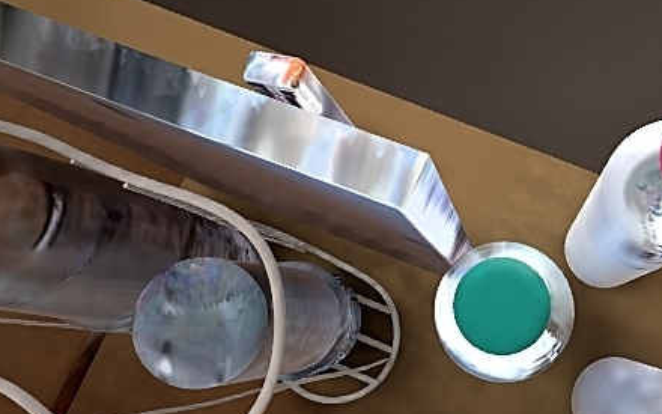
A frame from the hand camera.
- point <447, 276>/point <203, 339> closer to camera: Point <447, 276>.
- point <589, 223> camera range: 20.3 centimetres.
- point <265, 62> depth: 26.5 centimetres.
